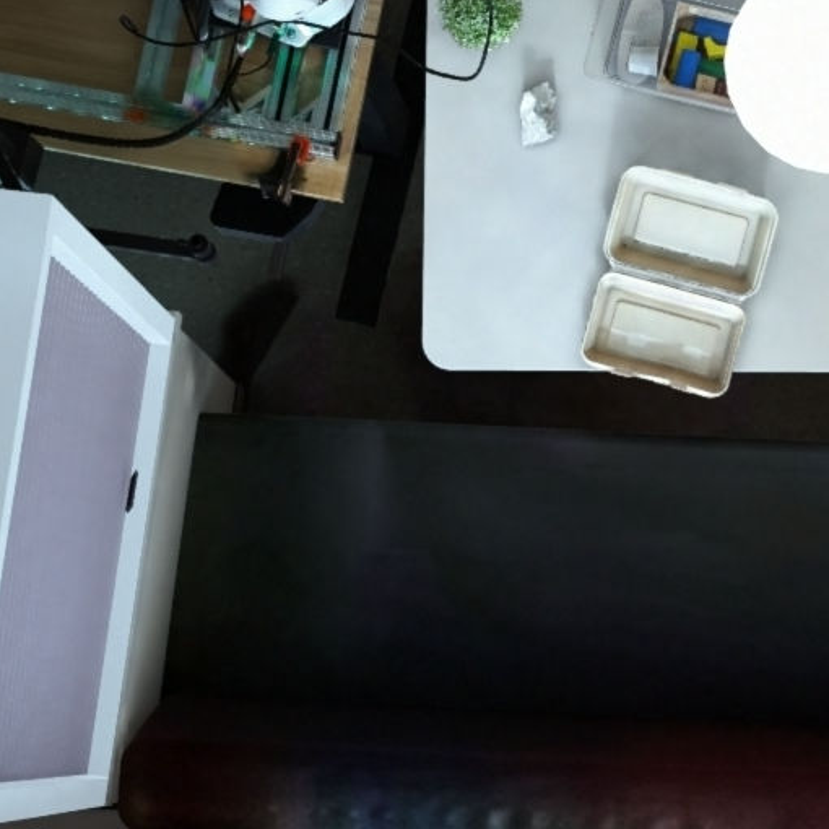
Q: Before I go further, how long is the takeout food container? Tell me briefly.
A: A ruler laid along the takeout food container would read about 31 centimetres.
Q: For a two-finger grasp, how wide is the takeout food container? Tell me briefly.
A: The real-world width of the takeout food container is close to 21 centimetres.
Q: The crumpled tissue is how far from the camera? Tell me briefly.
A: From where the picture was taken, the crumpled tissue is about 403 centimetres away.
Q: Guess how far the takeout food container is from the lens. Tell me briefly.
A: From the lens, the takeout food container is about 400 centimetres away.
